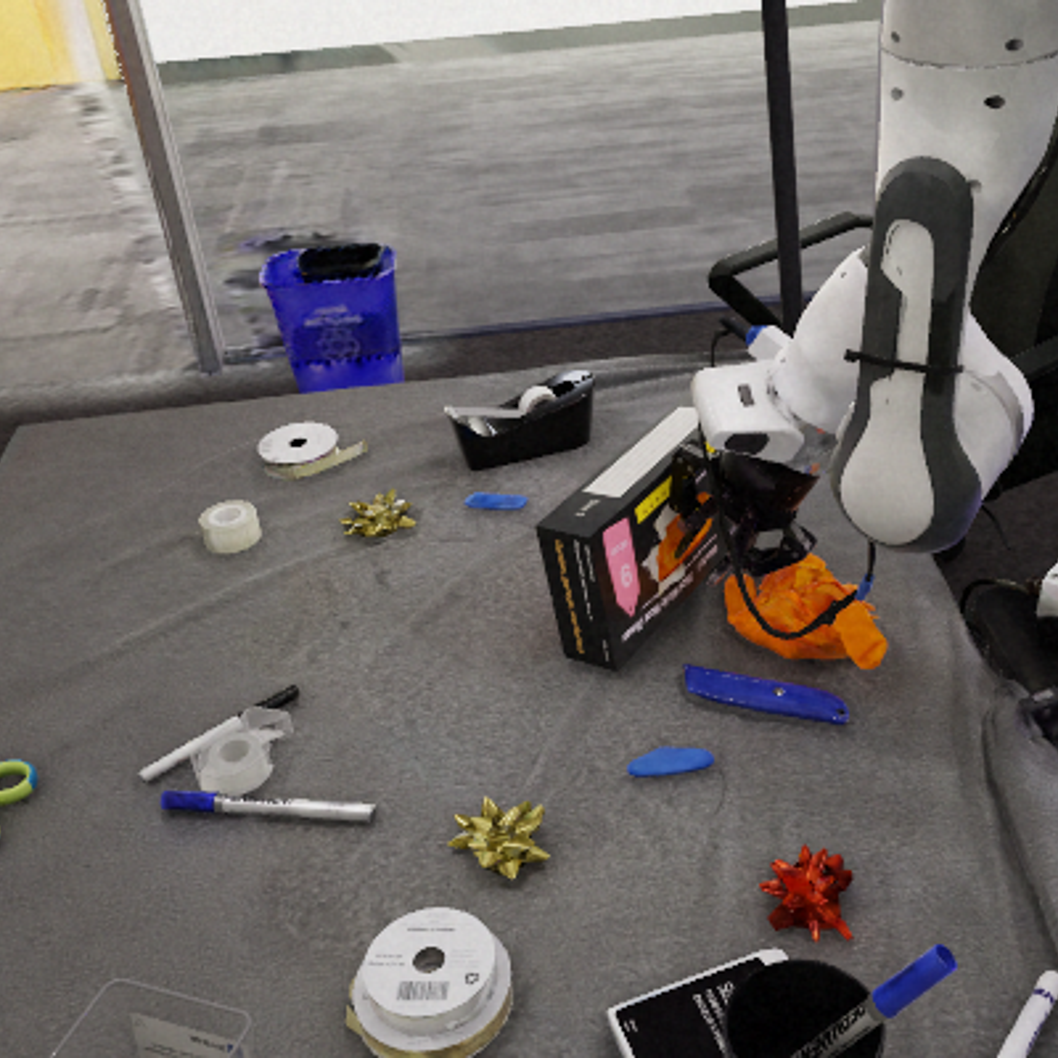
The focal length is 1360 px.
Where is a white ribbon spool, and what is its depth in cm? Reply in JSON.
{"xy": [419, 950], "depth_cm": 85.3}
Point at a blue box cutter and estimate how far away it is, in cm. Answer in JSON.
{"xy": [823, 702], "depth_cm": 106.6}
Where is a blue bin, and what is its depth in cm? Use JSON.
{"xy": [337, 337], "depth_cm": 276.1}
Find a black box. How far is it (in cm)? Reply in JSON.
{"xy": [614, 622], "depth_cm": 110.2}
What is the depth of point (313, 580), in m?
1.260
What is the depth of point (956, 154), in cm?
79.4
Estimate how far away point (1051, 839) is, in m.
0.924
